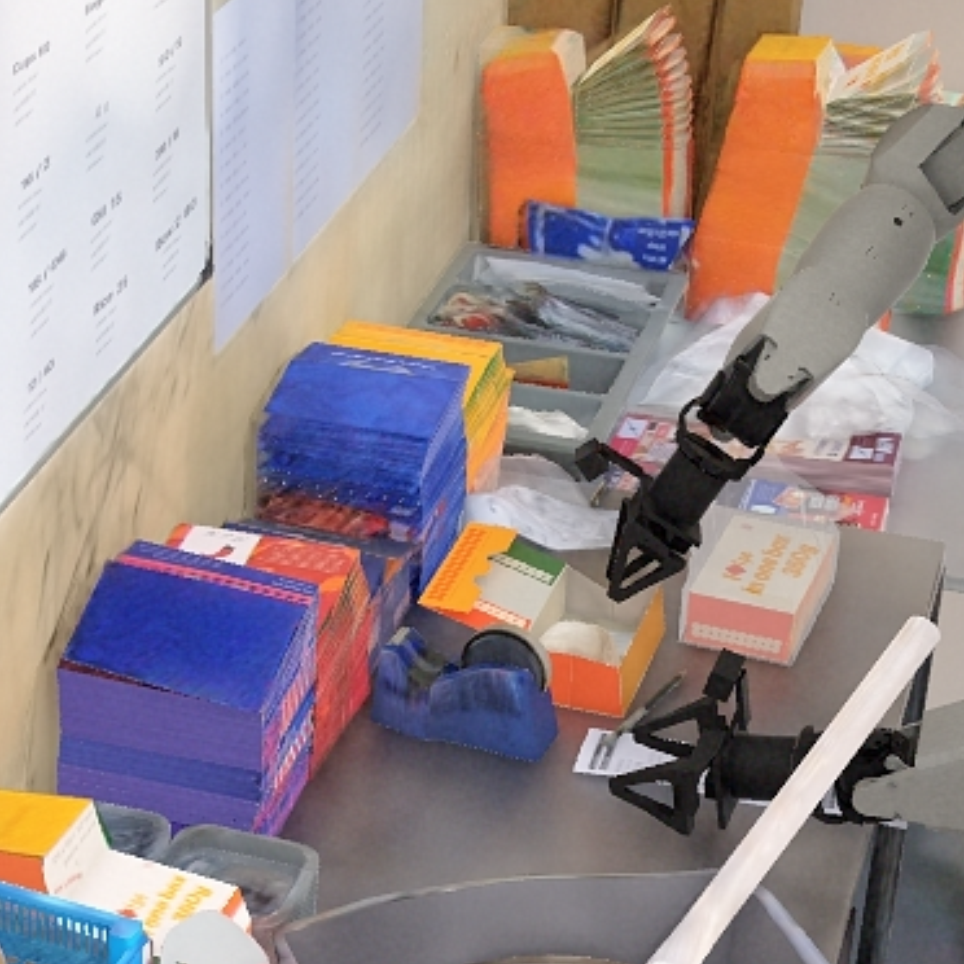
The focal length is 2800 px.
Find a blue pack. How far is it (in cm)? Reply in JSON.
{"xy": [568, 234], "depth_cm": 345.4}
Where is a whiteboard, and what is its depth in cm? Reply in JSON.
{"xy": [11, 231], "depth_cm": 208.7}
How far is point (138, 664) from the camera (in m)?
2.302
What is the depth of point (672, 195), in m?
3.445
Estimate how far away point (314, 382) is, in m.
2.803
